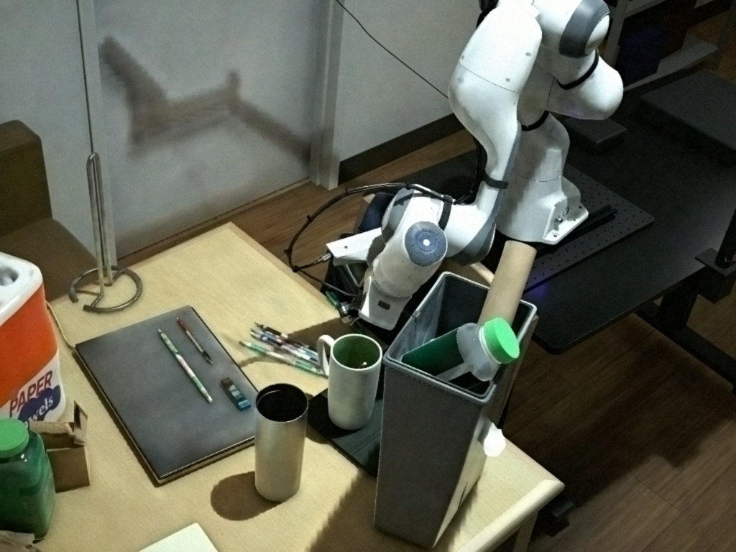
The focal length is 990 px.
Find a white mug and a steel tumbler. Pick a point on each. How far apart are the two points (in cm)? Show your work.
White mug: pixel (356, 399), depth ≈ 161.2 cm
Steel tumbler: pixel (273, 471), depth ≈ 150.6 cm
Gap across the image ≈ 15.7 cm
Depth gap = 161.2 - 150.6 = 10.6 cm
Total distance = sqrt(gap across the image^2 + depth gap^2) = sqrt(15.7^2 + 10.6^2) = 18.9 cm
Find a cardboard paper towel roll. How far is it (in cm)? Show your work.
Location: (509, 279)
Opposite edges: (492, 280), (523, 291)
Span in pixels = sqrt((523 - 492)^2 + (291 - 280)^2) = 33 px
Real span ≈ 4.6 cm
Depth = focal length * real span / span in pixels = 990 * 4.6 / 33 = 138.0 cm
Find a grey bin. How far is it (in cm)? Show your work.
Location: (426, 411)
Opposite edges: (383, 392), (483, 424)
Span in pixels = sqrt((483 - 383)^2 + (424 - 392)^2) = 105 px
Real span ≈ 14.4 cm
Depth = focal length * real span / span in pixels = 990 * 14.4 / 105 = 135.8 cm
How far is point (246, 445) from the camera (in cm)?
162.7
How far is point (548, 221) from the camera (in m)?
2.03
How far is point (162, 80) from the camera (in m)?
2.87
